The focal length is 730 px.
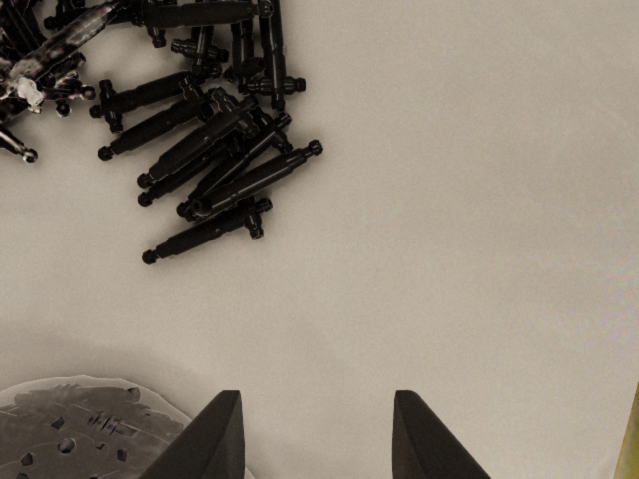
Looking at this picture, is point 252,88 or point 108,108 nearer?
point 252,88

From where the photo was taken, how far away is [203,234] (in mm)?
279

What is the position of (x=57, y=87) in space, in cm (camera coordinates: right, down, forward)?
(-10.3, -6.0, 28.9)

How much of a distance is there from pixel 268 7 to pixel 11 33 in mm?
98

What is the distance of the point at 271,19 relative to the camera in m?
0.264

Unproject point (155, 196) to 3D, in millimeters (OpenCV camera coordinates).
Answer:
(-64, -17, 286)

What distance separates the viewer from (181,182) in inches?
11.09

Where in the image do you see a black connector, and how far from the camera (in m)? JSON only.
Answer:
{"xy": [227, 121], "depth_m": 0.261}

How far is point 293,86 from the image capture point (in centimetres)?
26.5

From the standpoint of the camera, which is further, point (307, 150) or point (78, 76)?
point (78, 76)

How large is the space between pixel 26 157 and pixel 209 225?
3.34 inches

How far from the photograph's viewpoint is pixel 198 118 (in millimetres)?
277

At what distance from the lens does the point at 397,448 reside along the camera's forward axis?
0.106 metres

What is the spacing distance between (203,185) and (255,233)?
2.8 cm

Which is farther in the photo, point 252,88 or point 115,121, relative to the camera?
point 115,121

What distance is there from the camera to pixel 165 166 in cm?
27.2

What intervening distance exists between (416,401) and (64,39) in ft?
0.669

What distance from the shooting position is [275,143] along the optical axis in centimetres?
26.9
